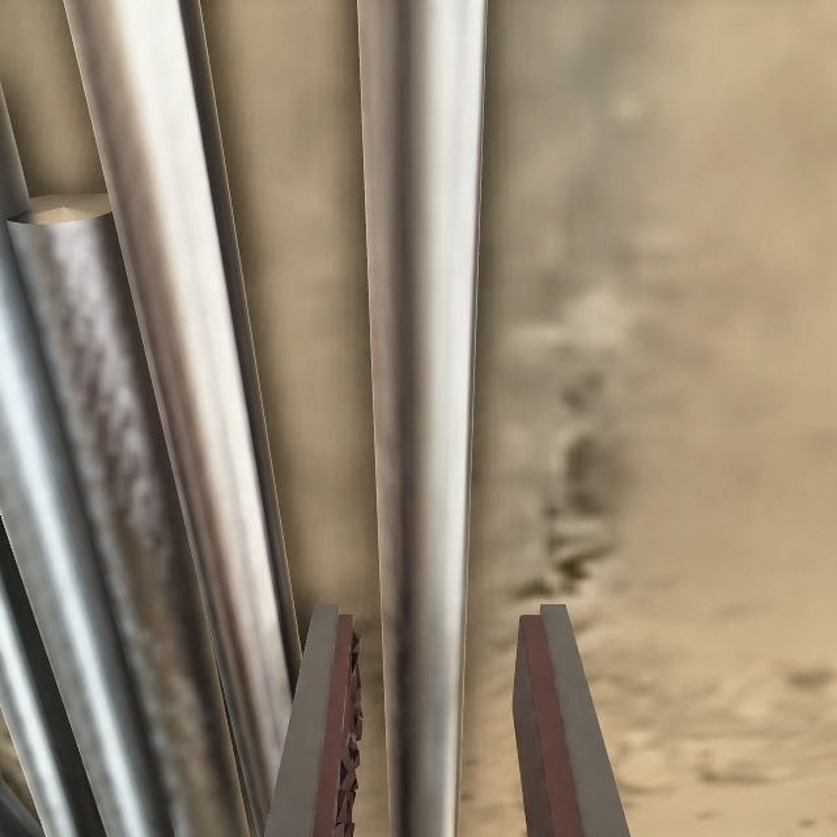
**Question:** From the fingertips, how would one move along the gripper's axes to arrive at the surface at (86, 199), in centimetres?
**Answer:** 4.0 centimetres to the left; 6.5 centimetres up; 0.7 centimetres forward.

